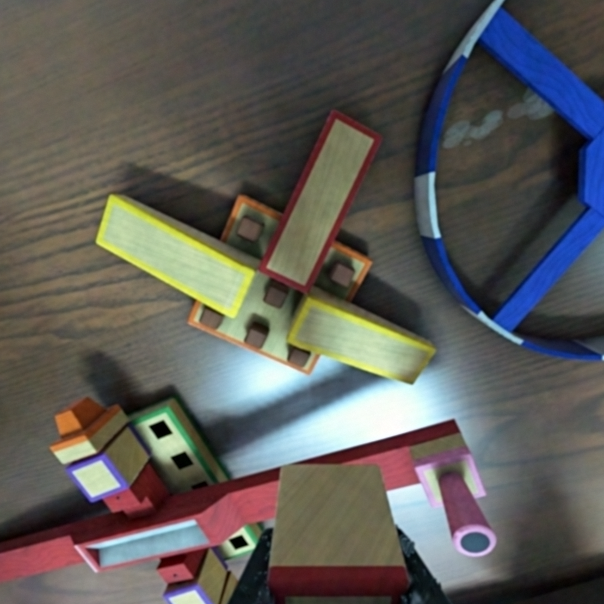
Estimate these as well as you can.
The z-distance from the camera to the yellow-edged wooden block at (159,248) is 0.175 meters.
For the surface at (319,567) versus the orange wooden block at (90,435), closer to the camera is the surface at (319,567).
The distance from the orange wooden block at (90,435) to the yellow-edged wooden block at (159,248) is 0.134 meters.
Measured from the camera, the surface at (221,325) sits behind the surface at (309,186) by 0.051 meters.
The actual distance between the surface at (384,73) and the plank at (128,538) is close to 0.367 meters.
